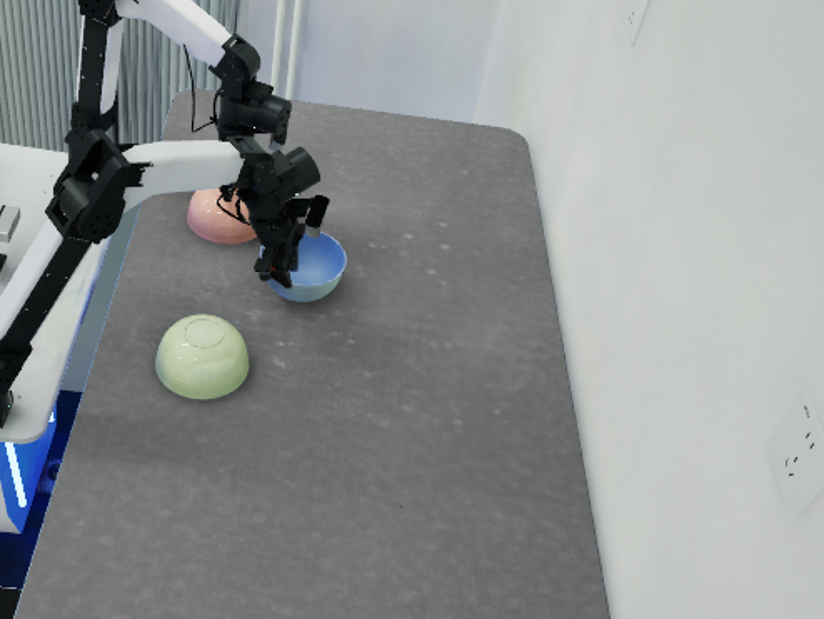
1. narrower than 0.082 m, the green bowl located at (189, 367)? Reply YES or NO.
NO
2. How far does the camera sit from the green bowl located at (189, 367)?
Relative to the camera, the green bowl located at (189, 367) sits at a depth of 1.46 m.
